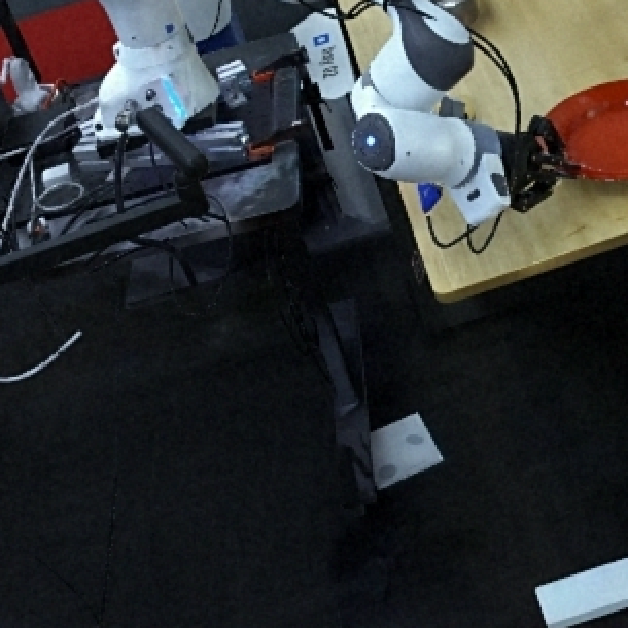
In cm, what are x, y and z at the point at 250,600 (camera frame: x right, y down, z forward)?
(-11.3, 51.4, 248.4)

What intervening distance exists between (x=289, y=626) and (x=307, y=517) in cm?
24.4

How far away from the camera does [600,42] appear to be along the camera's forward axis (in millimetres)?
2050

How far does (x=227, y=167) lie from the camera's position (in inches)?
85.86

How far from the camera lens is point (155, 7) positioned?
2111mm

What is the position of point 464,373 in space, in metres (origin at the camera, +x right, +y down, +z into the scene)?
(0.313, 0.124, 2.773)

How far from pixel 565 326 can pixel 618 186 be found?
1.055 metres

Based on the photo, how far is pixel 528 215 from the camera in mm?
1777

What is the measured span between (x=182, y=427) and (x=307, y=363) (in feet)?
0.989

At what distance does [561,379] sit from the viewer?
267.1cm

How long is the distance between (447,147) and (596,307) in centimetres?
132.3

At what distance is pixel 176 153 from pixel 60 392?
1.582m

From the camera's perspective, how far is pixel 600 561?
91.00 inches

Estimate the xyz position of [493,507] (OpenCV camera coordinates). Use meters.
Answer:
(0.330, 0.354, 2.472)

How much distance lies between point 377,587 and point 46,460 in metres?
0.900

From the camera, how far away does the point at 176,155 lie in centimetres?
166.3

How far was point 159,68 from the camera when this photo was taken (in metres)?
2.168

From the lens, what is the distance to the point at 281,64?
237.4 centimetres
